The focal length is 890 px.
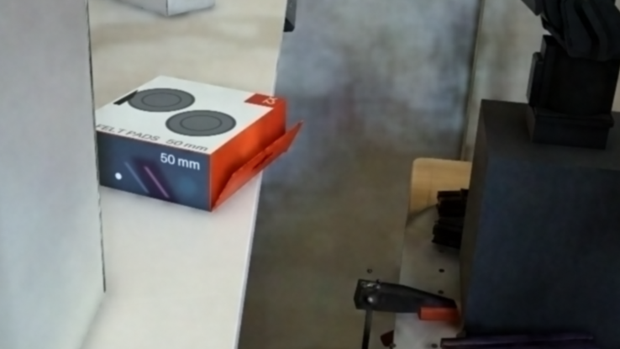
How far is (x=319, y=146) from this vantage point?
168.3 cm

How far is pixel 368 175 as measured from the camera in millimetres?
1707

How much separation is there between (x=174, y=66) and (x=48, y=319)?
1.660ft

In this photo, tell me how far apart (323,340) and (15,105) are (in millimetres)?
1576

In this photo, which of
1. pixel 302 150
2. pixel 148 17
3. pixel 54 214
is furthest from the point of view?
pixel 302 150

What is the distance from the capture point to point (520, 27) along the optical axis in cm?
153.6

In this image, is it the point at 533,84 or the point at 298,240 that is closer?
the point at 533,84

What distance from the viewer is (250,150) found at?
2.116ft

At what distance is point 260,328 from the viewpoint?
1859 millimetres

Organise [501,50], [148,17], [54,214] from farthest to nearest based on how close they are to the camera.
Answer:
[501,50]
[148,17]
[54,214]

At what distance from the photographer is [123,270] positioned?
0.534 meters

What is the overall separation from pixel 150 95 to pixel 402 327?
31.4cm

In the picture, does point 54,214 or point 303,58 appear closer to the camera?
point 54,214

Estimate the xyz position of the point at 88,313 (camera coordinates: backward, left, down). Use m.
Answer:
(-0.475, 0.118, 0.074)

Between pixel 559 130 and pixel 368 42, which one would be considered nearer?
pixel 559 130

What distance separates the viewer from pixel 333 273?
5.910ft

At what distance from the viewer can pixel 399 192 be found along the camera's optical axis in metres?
1.722

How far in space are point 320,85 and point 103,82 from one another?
32.82 inches

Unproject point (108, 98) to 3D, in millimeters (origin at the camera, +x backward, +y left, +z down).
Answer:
(-791, 178, -67)

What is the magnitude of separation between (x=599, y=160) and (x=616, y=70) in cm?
7.6

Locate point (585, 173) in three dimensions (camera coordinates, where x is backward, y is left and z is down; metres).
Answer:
(-0.716, -0.222, -0.001)

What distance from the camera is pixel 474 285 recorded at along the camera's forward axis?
77.2 cm

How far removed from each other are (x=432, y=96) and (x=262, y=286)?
522mm
